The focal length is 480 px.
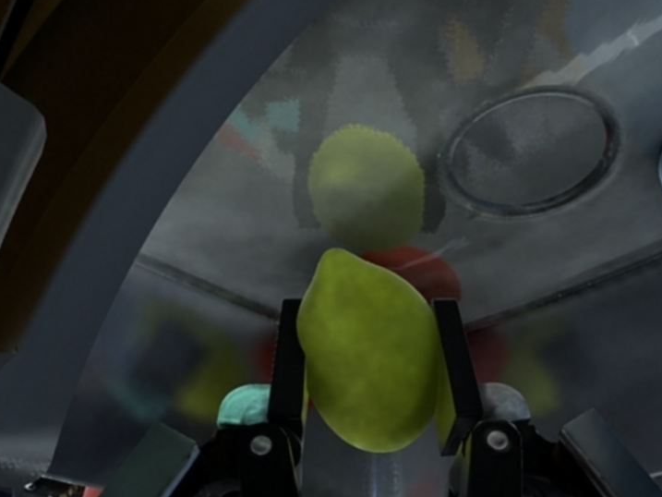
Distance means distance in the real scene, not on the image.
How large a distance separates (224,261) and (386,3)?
0.297 ft

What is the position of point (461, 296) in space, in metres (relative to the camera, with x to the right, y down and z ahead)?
(0.043, 0.016, 0.153)

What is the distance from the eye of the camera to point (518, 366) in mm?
156

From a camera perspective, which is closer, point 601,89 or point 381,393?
point 601,89

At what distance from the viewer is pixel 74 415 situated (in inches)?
4.25

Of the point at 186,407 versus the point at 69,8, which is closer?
the point at 186,407

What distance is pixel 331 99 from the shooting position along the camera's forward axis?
0.084m

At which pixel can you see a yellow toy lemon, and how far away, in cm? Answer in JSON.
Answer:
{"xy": [350, 339], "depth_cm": 10.1}

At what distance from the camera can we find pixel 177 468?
78 mm

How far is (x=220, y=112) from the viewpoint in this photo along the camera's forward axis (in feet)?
0.060

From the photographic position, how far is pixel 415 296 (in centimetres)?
11.3

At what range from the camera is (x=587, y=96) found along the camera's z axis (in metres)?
0.080

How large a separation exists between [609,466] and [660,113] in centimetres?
7.3

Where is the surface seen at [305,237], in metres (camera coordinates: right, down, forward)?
(-0.007, -0.003, 0.125)

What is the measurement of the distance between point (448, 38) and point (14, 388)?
0.247ft

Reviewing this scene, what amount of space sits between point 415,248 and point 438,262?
11 millimetres

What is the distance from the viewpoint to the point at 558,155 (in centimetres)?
9.7

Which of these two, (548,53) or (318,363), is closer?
(548,53)
